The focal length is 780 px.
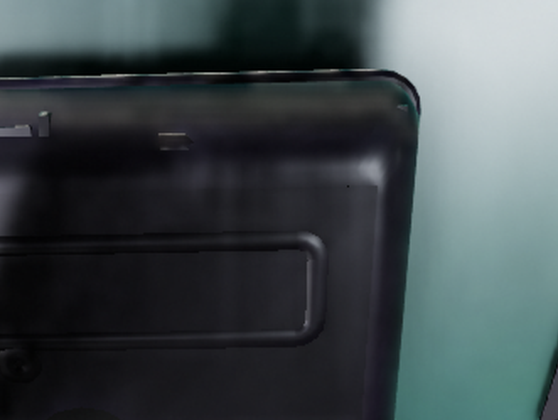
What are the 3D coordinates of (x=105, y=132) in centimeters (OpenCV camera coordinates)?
(-1.7, -0.7, 7.4)

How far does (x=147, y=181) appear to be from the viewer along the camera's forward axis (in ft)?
0.244

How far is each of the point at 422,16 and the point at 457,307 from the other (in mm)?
38

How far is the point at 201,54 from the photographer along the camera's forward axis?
0.293 ft

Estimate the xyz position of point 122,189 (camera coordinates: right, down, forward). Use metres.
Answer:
(-0.015, -0.002, 0.074)

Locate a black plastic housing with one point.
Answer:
[187, 287]

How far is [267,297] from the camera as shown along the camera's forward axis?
0.261 feet

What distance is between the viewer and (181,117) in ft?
0.246

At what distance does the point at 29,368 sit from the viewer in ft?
0.260

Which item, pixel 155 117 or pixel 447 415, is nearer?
pixel 155 117

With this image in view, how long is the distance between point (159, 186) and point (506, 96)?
0.044 m

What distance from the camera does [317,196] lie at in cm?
7.7

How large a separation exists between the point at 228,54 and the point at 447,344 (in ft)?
0.159

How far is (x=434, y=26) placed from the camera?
0.298ft

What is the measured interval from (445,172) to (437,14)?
19mm

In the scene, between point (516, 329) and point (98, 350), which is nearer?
point (98, 350)

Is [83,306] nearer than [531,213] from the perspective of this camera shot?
Yes

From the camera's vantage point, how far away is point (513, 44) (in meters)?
0.092
